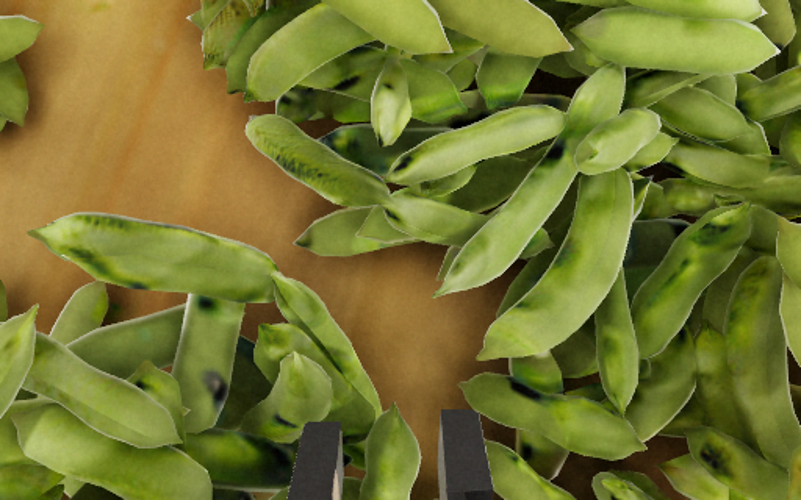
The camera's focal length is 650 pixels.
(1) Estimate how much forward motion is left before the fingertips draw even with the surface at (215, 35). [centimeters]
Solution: 7.8
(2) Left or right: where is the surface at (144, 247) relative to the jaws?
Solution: left
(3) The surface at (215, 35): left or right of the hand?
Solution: left
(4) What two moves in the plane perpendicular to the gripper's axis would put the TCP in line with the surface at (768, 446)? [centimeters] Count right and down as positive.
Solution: (8.4, 1.2)
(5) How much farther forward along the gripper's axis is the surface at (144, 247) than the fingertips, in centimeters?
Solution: 2.2
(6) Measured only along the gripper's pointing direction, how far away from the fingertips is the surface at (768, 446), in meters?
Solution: 0.010
